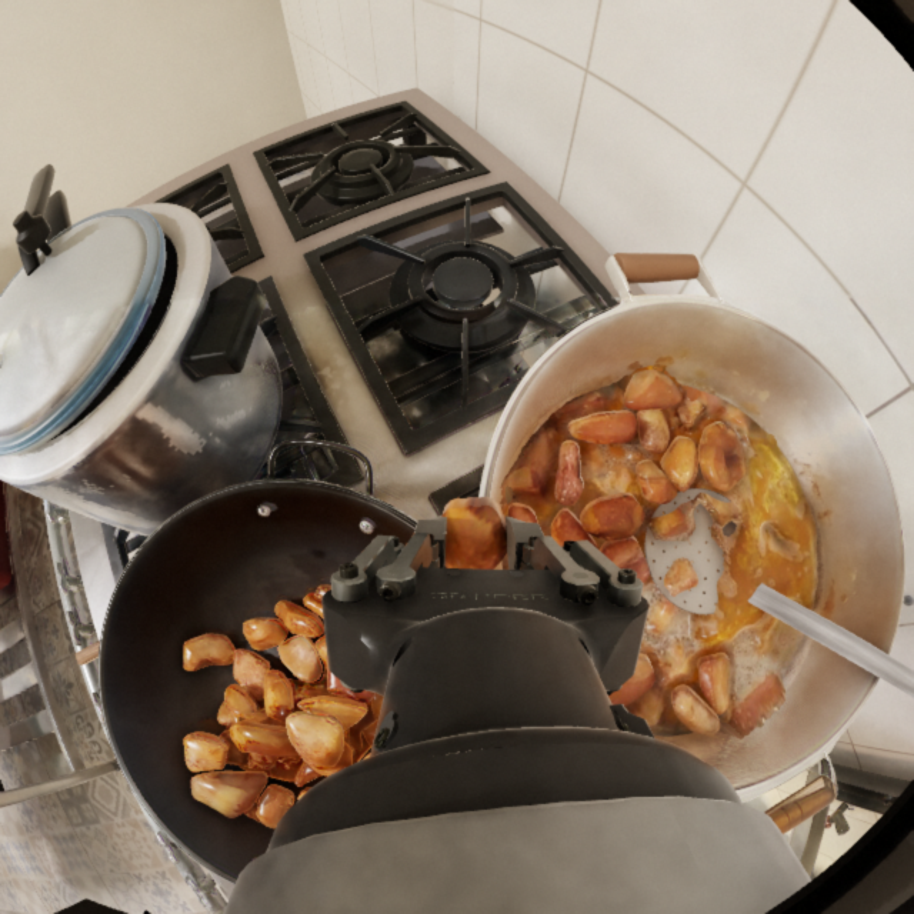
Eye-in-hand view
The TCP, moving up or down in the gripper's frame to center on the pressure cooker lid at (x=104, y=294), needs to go 140 mm up.
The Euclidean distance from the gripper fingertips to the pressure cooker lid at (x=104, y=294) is 277 mm.
